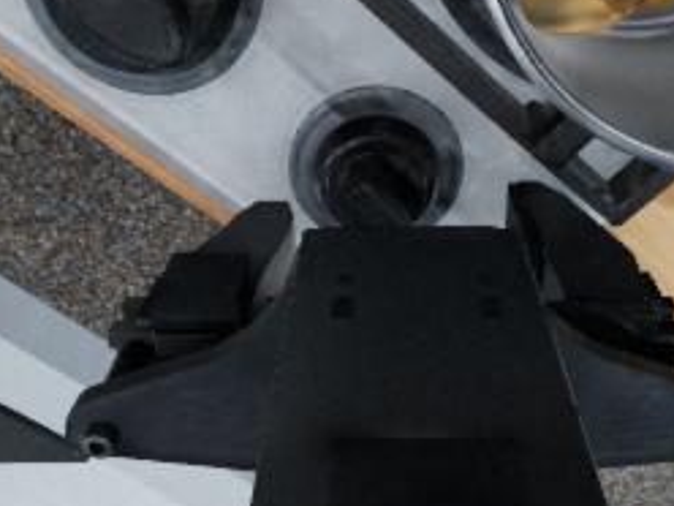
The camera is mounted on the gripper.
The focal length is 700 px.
Q1. I'd like the distance from the camera to the stove knob located at (x=376, y=178).
A) 5.6 centimeters
B) 10.0 centimeters
C) 32.5 centimeters
D) 18.0 centimeters
A1. D

Q2. Give me the range from the camera to the point at (x=512, y=257).
A) 15.5 centimeters
B) 2.6 centimeters
C) 8.6 centimeters
D) 4.8 centimeters
A2. C

Q3. If I'm looking through this camera, how far away is the point at (x=362, y=126)?
A) 1.9 centimeters
B) 4.0 centimeters
C) 18.1 centimeters
D) 8.5 centimeters
A3. C

Q4. depth from camera for the point at (x=107, y=442)
A) 7.4 centimeters
B) 10.9 centimeters
A4. B

